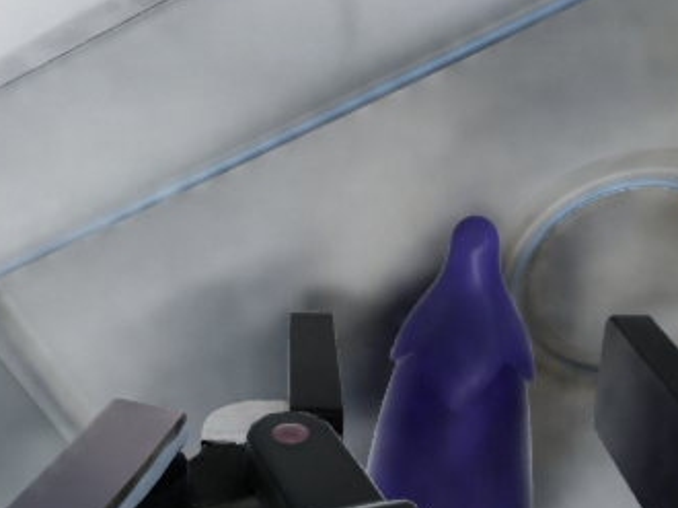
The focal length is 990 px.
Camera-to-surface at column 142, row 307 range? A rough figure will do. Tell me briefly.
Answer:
Looks like 7in.
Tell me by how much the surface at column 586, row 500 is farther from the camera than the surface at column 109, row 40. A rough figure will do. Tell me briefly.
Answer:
5in more distance.
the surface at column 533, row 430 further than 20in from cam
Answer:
No
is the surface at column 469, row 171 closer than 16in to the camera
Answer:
Yes
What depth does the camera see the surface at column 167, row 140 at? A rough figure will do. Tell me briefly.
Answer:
Looks like 3in.
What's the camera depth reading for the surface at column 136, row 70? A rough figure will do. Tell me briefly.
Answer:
Its depth is about 3in.
